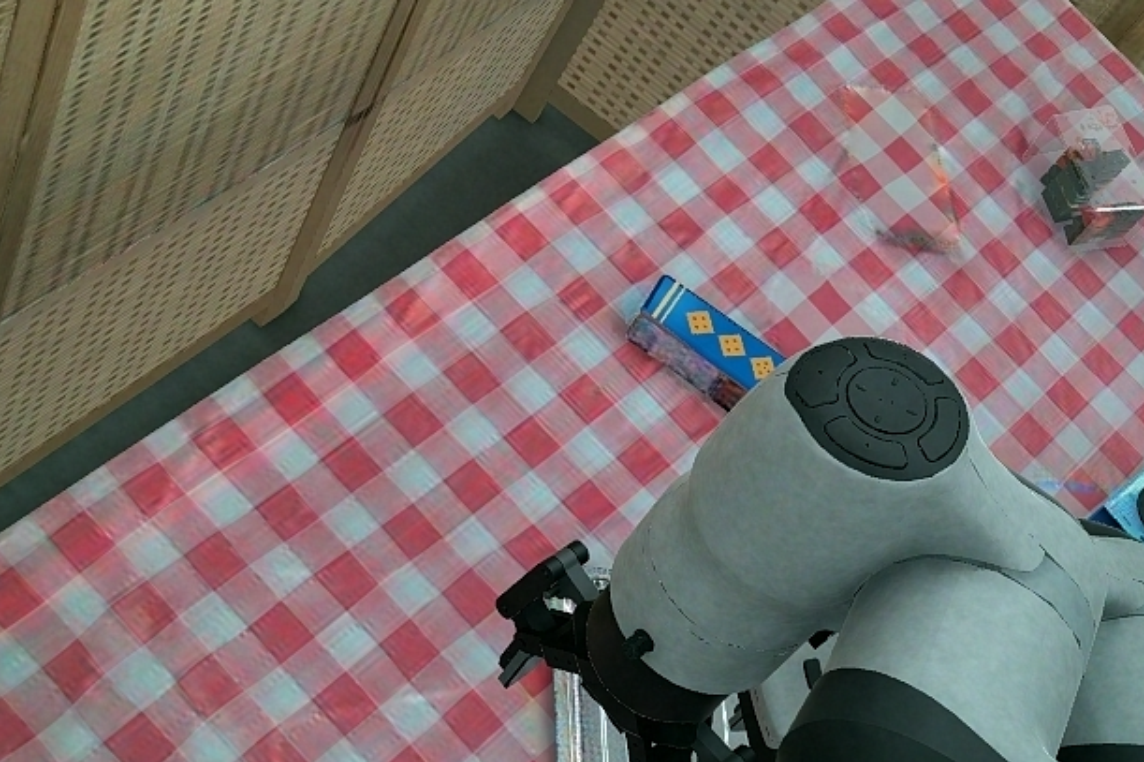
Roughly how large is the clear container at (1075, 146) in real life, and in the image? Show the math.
True span: about 13.4 cm
Opposite edges: (1052, 114), (1121, 246)
Apparent span = sqrt((1121 - 1052)^2 + (246 - 114)^2) = 149 px
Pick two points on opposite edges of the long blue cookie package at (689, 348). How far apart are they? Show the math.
True span: about 5.6 cm
Opposite edges: (674, 371), (717, 310)
Apparent span = sqrt((717 - 674)^2 + (371 - 310)^2) = 75 px
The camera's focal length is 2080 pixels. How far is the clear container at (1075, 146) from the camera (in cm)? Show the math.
Depth = focal length * true span / apparent span = 2080 * 13.4 / 149 = 187.1 cm
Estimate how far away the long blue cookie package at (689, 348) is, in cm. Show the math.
Depth = focal length * true span / apparent span = 2080 * 5.6 / 75 = 155.3 cm
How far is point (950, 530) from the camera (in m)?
0.799
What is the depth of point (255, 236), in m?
2.113
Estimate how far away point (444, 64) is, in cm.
222.0
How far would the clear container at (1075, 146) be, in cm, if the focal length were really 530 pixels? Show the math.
Depth = focal length * true span / apparent span = 530 * 13.4 / 149 = 47.7 cm
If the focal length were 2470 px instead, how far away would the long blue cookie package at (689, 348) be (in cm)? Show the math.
Depth = focal length * true span / apparent span = 2470 * 5.6 / 75 = 184.4 cm
